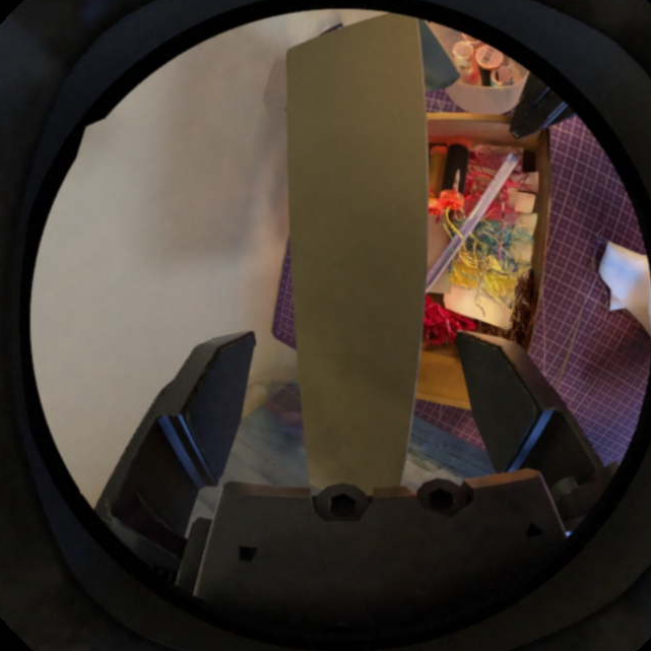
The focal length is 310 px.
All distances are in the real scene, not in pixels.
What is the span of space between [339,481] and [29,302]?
0.487 feet

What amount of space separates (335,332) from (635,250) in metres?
0.255

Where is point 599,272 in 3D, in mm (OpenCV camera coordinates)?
(212, -40, 169)

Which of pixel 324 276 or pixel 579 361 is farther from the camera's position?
pixel 579 361

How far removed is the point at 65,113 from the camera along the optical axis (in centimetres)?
0.9

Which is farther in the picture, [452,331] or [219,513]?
[452,331]

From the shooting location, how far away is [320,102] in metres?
0.084

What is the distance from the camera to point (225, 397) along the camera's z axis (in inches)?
3.16

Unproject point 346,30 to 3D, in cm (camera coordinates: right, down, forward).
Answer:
(0.6, -9.7, 6.9)

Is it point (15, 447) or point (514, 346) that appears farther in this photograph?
point (514, 346)

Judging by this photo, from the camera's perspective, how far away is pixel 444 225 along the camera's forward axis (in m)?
0.221

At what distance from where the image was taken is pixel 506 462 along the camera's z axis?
0.210ft

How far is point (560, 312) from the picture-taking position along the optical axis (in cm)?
20.4

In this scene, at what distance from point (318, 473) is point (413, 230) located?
4.83 inches

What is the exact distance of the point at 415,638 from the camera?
9mm

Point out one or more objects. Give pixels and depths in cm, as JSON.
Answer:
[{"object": "clear pen", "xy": [511, 159], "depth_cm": 16.6}, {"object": "black thread spool", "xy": [457, 172], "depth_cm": 18.6}]

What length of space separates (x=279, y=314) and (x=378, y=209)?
0.285 metres

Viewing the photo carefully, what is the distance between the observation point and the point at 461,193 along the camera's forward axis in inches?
7.49
